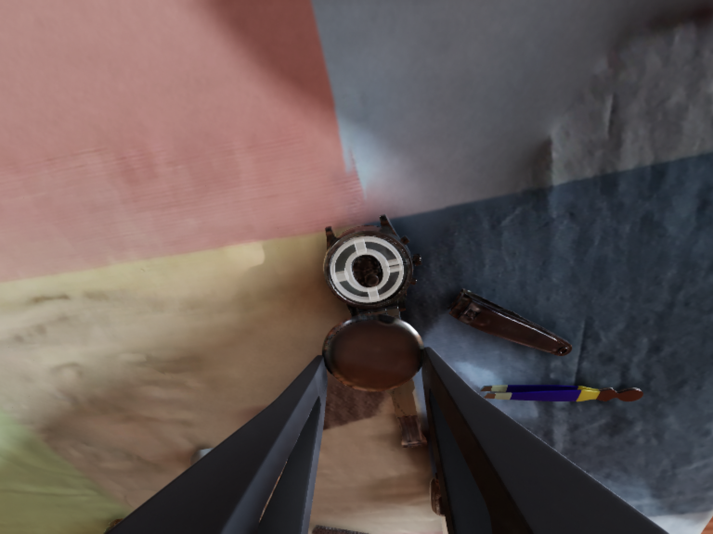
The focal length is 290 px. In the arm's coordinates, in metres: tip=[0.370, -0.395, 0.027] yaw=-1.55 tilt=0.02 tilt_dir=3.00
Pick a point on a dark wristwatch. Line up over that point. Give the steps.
Dark wristwatch: at (354, 307)
Going straight down, the gripper lands at: (373, 305)
Gap right in the picture ≈ -0.010 m
Gap up in the picture ≈ -0.003 m
Picture right, in the arm's axes = (cos(yaw), sin(yaw)) = (cos(-1.55), sin(-1.55)) = (0.021, -1.000)
Picture up, in the arm's axes = (-sin(yaw), cos(yaw)) = (1.000, 0.021)
Move = gap right · picture right + gap up · picture up = -0.010 · (0.021, -1.000) + (-0.003) · (1.000, 0.021) = (-0.003, 0.010) m
Target = tip + move = (0.370, -0.395) + (-0.003, 0.010) = (0.367, -0.385) m
Length of the move = √((-0.003)² + 0.010²) = 0.010 m
Lined up already (within 0.02 m)? 0.010 < 0.02, so yes
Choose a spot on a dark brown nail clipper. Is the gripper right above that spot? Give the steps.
Dark brown nail clipper: at (482, 317)
Going straight down, the gripper lands at: (373, 305)
Gap right in the picture ≈ 0.057 m
Gap up in the picture ≈ -0.008 m
Picture right, in the arm's axes = (cos(yaw), sin(yaw)) = (cos(-1.55), sin(-1.55)) = (0.021, -1.000)
Picture up, in the arm's axes = (-sin(yaw), cos(yaw)) = (1.000, 0.021)
Move = gap right · picture right + gap up · picture up = 0.057 · (0.021, -1.000) + (-0.008) · (1.000, 0.021) = (-0.007, -0.057) m
Target = tip + move = (0.370, -0.395) + (-0.007, -0.057) = (0.363, -0.452) m
Length of the move = √((-0.007)² + (-0.057)²) = 0.057 m
Lined up (within 0.02 m)? 0.057 ≥ 0.02, so no
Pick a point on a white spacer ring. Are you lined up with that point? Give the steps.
White spacer ring: at (381, 257)
Going straight down, the gripper lands at: (373, 305)
Gap right in the picture ≈ 0.005 m
Gap up in the picture ≈ 0.027 m
Picture right, in the arm's axes = (cos(yaw), sin(yaw)) = (cos(-1.55), sin(-1.55)) = (0.021, -1.000)
Picture up, in the arm's axes = (-sin(yaw), cos(yaw)) = (1.000, 0.021)
Move = gap right · picture right + gap up · picture up = 0.005 · (0.021, -1.000) + 0.027 · (1.000, 0.021) = (0.027, -0.004) m
Target = tip + move = (0.370, -0.395) + (0.027, -0.004) = (0.397, -0.399) m
Length of the move = √(0.027² + (-0.004)²) = 0.027 m
Lined up (within 0.02 m)? 0.027 ≥ 0.02, so no
